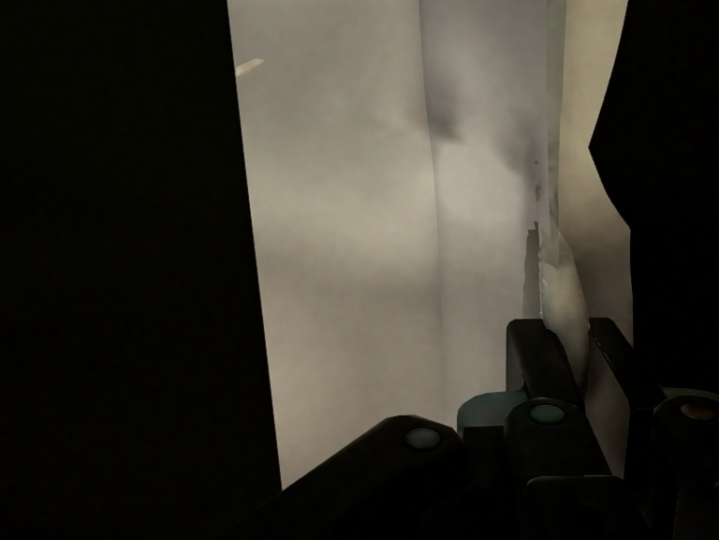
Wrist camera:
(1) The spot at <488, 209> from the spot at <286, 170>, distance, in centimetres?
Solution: 4.6 cm
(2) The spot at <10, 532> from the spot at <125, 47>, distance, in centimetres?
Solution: 13.0 cm
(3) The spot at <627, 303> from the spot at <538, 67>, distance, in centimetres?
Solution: 7.1 cm
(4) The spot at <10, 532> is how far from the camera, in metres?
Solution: 0.226 m
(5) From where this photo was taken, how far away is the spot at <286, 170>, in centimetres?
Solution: 19.2 cm
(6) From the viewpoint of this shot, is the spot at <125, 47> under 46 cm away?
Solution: yep
